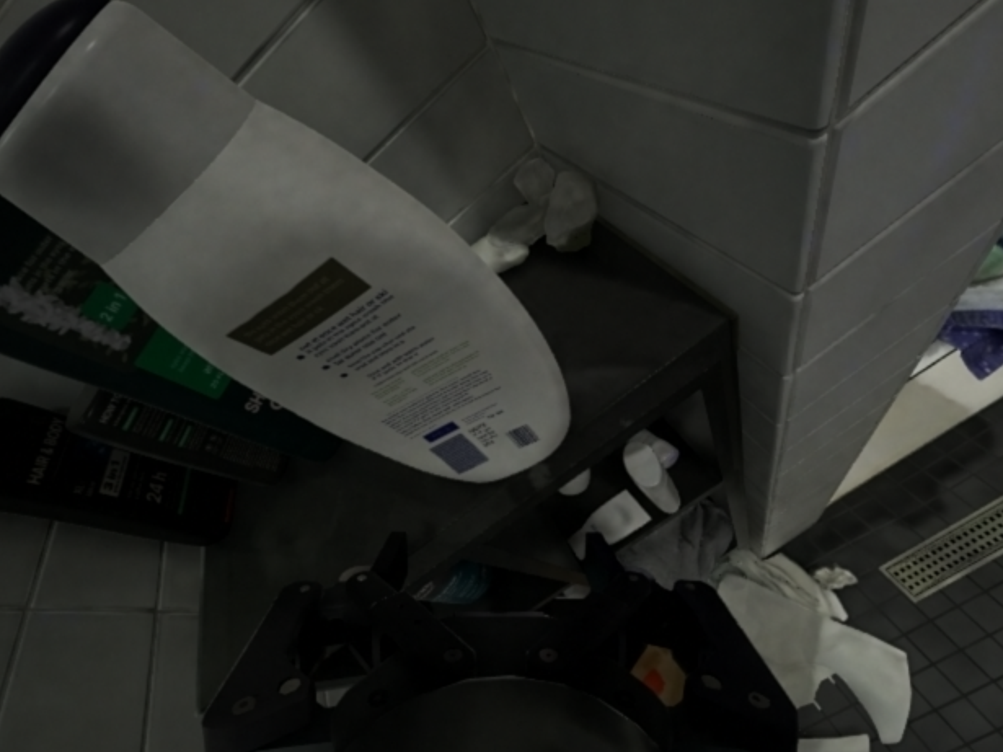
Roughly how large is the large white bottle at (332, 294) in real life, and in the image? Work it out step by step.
Real size ≈ 18.4 cm
Edge pixels: (186, 190), (552, 451)
Size in pixels = √((552 − 186)² + (451 − 190)²) = 450 px
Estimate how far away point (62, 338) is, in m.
0.203
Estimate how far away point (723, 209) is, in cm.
17.7
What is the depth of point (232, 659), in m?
0.300
